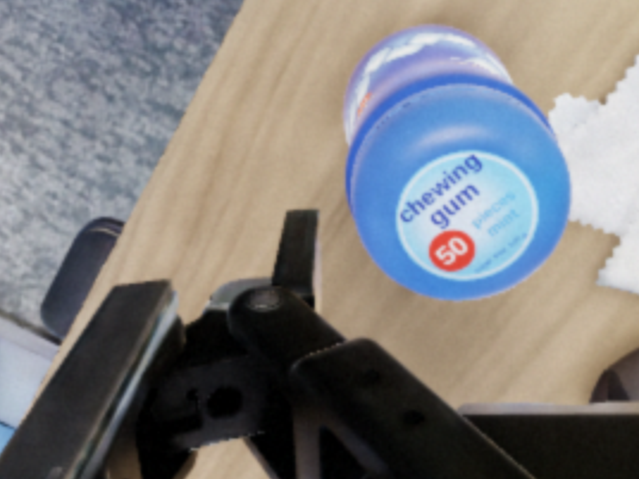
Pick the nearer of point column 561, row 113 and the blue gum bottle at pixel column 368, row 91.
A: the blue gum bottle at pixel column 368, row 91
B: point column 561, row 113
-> A
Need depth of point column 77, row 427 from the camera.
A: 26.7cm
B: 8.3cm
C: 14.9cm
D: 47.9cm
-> B
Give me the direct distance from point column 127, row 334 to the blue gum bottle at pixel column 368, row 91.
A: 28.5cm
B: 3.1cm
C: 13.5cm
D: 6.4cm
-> C
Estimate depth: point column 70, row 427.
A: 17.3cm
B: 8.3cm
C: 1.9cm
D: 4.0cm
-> B
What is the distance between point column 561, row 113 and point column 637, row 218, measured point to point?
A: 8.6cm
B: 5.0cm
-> B
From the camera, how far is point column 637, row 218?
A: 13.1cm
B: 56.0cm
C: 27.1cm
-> C
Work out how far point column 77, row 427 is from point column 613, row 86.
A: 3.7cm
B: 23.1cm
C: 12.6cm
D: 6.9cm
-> B
